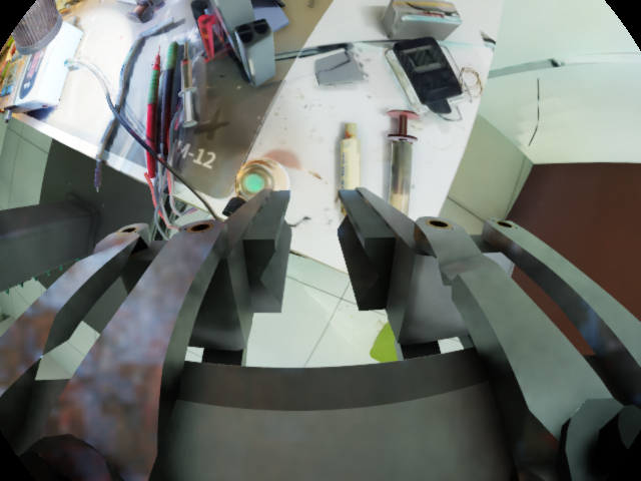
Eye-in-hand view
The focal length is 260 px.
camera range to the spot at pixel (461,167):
99.9 cm
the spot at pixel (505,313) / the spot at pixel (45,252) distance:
77.9 cm
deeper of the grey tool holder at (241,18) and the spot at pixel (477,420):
the grey tool holder at (241,18)
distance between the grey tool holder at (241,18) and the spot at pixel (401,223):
19.8 cm
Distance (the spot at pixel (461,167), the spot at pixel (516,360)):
120.6 cm
